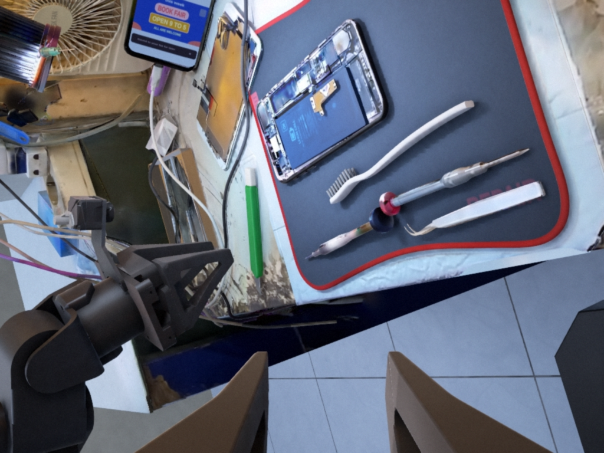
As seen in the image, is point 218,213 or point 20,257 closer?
point 218,213

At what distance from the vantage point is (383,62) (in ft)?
1.469

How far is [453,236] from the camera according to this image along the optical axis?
1.402 feet

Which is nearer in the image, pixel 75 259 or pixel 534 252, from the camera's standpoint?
pixel 534 252

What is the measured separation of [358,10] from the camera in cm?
45.7

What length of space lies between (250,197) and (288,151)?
0.086 metres

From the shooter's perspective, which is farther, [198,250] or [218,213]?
[218,213]

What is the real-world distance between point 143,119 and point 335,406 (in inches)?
51.29

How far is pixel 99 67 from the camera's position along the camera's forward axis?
2.344 ft

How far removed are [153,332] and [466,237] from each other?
273 millimetres

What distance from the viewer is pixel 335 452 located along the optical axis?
194.2 centimetres

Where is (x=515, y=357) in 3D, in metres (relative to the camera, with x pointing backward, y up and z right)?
(-1.318, -0.267, 0.436)

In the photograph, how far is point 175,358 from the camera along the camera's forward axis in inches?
30.27

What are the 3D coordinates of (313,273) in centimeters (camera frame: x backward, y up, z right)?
(-56.8, -4.1, 1.0)

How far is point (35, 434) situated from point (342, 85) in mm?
362

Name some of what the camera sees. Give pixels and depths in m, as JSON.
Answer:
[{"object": "detached phone screen", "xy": [215, 122], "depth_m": 0.655}, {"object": "opened phone", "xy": [355, 98], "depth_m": 0.471}, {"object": "blue capped screwdriver", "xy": [377, 224], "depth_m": 0.461}, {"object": "socket adapter", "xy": [25, 161], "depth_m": 0.719}, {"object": "white toothbrush", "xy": [401, 149], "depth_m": 0.438}]

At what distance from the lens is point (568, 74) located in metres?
0.343

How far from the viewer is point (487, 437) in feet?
0.339
